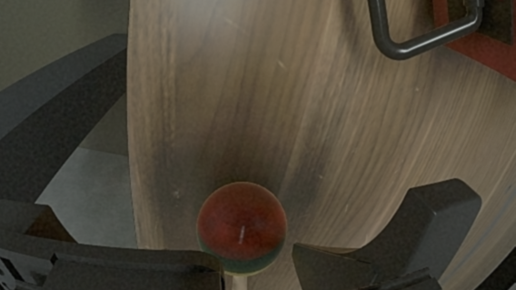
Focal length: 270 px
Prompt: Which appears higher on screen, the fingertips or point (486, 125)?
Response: point (486, 125)

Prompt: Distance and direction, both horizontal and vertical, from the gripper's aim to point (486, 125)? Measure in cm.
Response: right 23.3 cm, then up 6.4 cm

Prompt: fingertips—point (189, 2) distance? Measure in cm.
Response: 14.4 cm

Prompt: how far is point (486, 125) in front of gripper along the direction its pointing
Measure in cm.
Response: 3.9 cm

